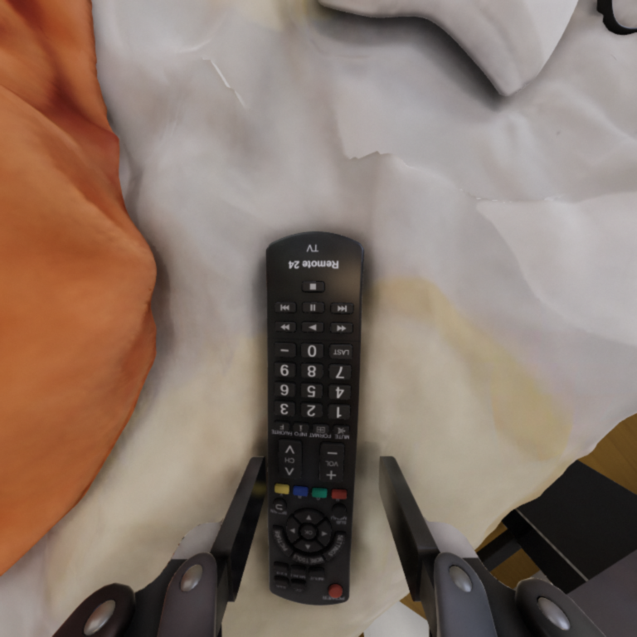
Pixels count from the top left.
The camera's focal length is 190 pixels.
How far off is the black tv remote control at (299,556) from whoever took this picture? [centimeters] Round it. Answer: 11
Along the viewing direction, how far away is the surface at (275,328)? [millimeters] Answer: 97
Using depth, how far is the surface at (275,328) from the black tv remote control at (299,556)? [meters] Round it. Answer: 0.13
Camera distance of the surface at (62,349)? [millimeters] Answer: 65
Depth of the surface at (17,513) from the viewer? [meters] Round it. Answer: 0.07
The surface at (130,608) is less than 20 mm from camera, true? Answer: No.
